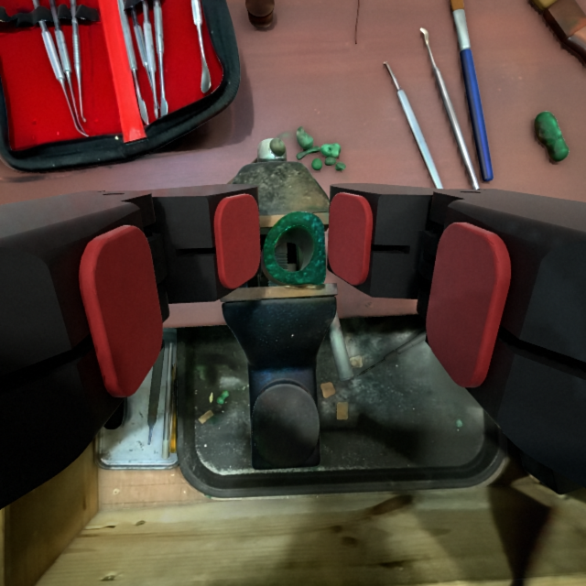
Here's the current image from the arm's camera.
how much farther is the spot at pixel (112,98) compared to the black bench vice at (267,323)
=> 10.5 cm
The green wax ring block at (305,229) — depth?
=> 15.2 cm
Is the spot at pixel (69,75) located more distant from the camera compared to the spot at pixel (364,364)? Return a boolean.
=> False
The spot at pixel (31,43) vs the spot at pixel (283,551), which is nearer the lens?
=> The spot at pixel (31,43)
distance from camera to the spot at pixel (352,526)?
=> 39.9 cm
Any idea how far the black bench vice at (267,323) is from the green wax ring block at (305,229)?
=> 5.4 cm
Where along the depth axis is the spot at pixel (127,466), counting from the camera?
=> 44.9 cm
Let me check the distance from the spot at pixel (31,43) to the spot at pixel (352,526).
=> 57.0 cm
